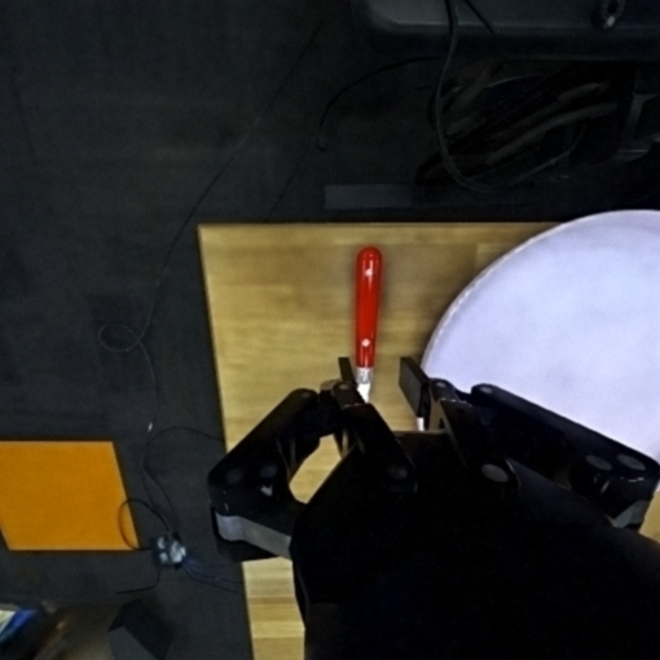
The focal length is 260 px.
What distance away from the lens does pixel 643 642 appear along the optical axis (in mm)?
25

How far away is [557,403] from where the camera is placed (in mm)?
208

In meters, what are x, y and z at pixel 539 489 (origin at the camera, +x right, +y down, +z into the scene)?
(0.058, 0.044, 0.071)

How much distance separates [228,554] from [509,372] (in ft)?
0.699

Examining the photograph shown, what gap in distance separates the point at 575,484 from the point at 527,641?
7.8 centimetres

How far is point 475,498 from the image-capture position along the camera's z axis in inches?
2.65

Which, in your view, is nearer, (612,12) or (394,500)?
(394,500)

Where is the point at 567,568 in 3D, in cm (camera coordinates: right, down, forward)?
(2.9, 2.9, 3.1)

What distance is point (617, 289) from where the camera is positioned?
0.604ft

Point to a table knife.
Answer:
[366,293]

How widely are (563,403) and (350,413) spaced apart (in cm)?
21.5

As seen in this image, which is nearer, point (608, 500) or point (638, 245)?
point (608, 500)

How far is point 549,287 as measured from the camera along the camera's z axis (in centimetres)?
18.3

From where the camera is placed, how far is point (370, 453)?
7.8cm

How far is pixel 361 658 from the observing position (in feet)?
0.110

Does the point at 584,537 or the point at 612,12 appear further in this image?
the point at 612,12

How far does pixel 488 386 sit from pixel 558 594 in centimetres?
10.5

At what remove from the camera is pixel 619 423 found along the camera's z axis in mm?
214
